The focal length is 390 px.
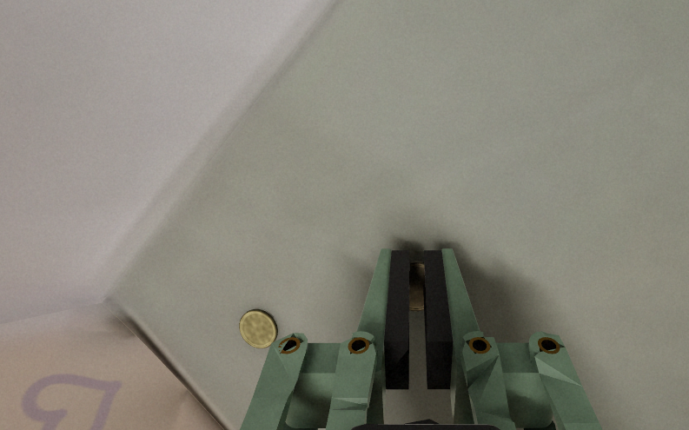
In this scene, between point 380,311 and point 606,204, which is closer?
point 380,311

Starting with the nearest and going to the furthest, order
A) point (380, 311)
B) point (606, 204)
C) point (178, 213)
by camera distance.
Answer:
point (380, 311), point (606, 204), point (178, 213)

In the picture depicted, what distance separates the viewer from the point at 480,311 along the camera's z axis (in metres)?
0.182

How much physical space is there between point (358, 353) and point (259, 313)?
0.125 m

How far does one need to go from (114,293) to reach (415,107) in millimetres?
209

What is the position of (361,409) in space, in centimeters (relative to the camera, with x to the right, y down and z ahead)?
(0.5, 4.6, 9.5)

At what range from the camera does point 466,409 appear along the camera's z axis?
11.1 cm

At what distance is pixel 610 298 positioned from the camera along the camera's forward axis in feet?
0.521

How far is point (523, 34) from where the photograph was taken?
0.149m

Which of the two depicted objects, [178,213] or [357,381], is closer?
[357,381]

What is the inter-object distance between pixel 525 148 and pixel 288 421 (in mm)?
137

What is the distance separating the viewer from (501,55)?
15.4 cm

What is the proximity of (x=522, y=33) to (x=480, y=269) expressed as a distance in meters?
0.108

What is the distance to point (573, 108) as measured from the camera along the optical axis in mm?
148

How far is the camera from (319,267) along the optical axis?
0.208 meters

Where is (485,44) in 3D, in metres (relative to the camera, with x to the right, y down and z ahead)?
(0.062, -0.075, 0.156)

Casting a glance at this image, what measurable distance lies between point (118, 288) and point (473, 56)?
0.238 m

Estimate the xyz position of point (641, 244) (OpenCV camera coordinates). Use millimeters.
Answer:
(131, 13, 149)

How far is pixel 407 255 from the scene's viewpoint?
15.7cm

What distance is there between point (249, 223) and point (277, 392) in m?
0.125

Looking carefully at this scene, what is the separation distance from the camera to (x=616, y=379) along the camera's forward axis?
0.165 m

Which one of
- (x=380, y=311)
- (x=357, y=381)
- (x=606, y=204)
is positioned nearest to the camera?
(x=357, y=381)

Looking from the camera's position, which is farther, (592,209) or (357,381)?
(592,209)
